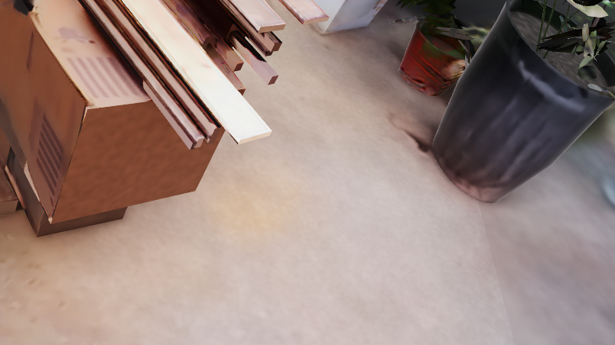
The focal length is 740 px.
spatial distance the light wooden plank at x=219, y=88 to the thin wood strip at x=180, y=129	10cm
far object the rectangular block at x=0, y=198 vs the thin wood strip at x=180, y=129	the rectangular block
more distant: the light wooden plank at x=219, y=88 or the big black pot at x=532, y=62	the big black pot
